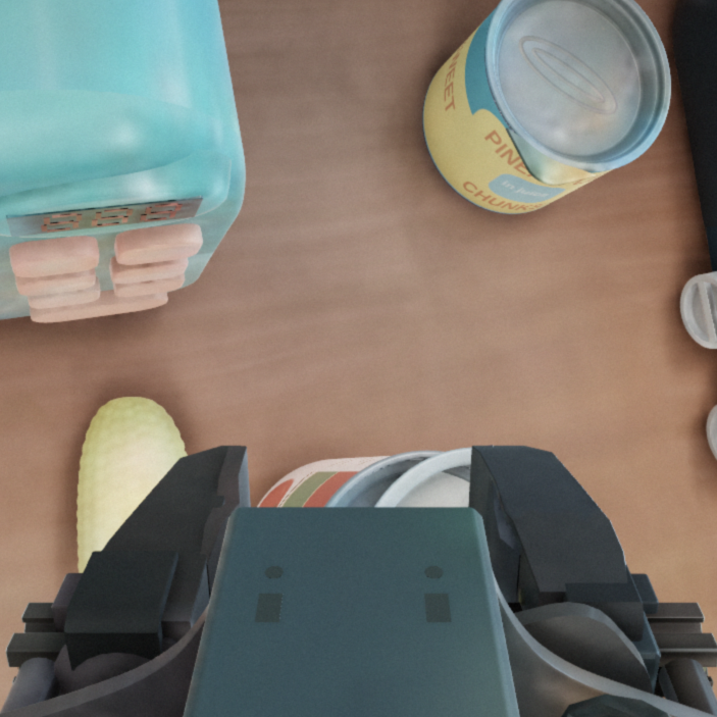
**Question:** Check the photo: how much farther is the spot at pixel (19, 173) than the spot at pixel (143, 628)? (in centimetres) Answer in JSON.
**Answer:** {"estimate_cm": 2.4}

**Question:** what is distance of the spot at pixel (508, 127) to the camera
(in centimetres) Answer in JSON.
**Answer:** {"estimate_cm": 27.9}

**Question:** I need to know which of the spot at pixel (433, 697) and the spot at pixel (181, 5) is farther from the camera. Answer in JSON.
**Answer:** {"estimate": "spot at pixel (181, 5)"}

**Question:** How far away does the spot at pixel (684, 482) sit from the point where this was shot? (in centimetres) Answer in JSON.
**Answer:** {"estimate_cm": 34.5}

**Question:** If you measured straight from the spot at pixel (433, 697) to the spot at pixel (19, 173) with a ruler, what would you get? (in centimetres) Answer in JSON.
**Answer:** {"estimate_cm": 10.9}

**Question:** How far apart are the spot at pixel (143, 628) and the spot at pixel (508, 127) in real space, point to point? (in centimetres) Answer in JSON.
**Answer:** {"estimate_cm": 20.0}

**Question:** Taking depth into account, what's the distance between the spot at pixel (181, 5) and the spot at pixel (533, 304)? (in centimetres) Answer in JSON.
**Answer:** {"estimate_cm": 19.7}

